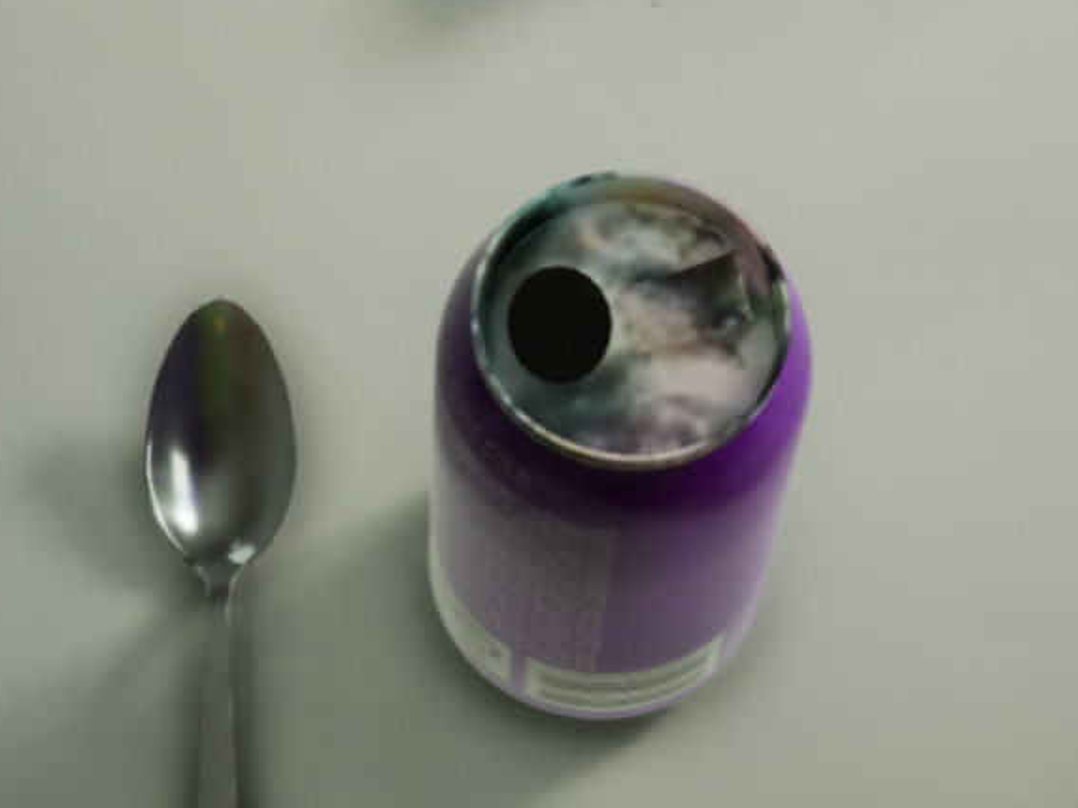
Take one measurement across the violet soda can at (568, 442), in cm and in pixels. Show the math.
Physical size ~ 6.5 cm
Endpoints: (432, 438), (796, 450)
Apparent size = sqrt((796 - 432)**2 + (450 - 438)**2) = 364 px
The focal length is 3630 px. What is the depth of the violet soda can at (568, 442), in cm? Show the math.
Depth = focal length * physical size / apparent size = 3630 * 6.5 / 364 = 64.8 cm
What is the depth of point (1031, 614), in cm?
72.3
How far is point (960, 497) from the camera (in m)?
0.73
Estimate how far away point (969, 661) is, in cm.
71.7
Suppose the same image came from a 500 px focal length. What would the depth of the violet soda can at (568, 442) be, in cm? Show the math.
Depth = focal length * physical size / apparent size = 500 * 6.5 / 364 = 8.9 cm
